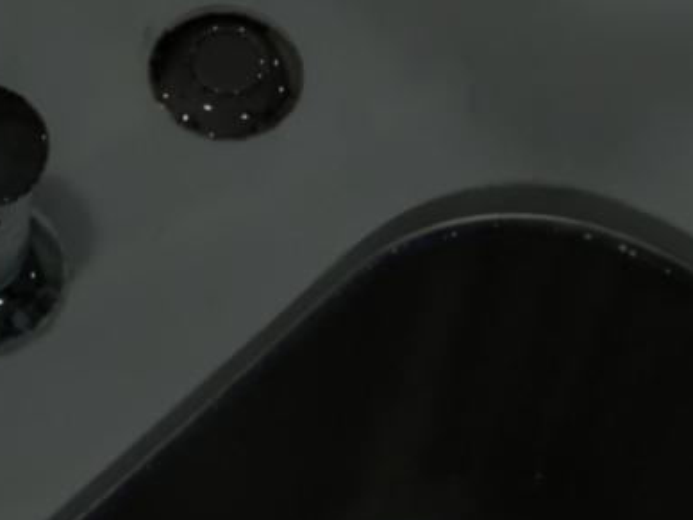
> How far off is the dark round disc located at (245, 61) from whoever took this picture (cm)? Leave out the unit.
99.2
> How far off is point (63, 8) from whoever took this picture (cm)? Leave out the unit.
100.3
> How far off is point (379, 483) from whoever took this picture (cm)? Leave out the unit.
114.1
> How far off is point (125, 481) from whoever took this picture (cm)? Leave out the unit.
95.5
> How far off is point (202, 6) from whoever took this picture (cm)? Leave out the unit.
100.8
